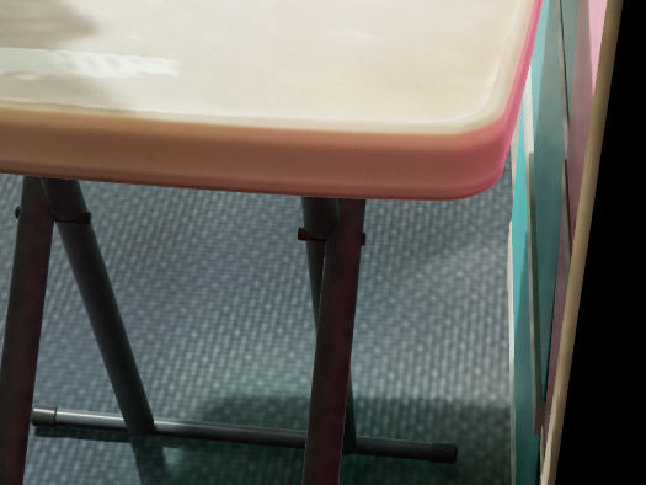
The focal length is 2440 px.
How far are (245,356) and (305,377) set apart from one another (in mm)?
69

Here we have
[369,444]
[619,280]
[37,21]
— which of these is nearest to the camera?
[619,280]

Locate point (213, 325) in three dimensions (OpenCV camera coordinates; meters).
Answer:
(-0.111, 0.084, 2.472)

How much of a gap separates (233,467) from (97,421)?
135mm

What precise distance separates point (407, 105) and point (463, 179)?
0.050 m

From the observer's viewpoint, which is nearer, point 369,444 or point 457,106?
point 457,106

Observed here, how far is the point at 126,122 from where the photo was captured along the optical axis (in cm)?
130.7

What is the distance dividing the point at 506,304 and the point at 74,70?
124.3 cm

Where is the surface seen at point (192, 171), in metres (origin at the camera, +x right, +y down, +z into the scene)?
(-0.071, -0.038, 1.317)

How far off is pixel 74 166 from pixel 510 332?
3.759 ft

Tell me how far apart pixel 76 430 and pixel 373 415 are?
0.935 ft

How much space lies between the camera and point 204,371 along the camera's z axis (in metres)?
2.400

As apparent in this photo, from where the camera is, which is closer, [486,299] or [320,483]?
[320,483]

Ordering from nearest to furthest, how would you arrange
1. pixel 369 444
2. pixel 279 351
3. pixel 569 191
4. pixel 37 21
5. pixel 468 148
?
pixel 468 148, pixel 37 21, pixel 569 191, pixel 369 444, pixel 279 351

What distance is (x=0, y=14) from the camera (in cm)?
140.3

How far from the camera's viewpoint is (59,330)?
2.452 meters

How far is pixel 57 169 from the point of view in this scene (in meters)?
1.325

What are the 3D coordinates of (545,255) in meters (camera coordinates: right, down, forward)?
(0.177, 0.010, 1.938)

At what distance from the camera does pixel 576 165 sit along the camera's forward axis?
1.617 m

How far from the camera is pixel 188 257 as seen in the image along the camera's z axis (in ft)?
8.482

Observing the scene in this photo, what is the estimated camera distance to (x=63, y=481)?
87.86 inches

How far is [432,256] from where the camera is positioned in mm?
2610

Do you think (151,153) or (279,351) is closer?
(151,153)
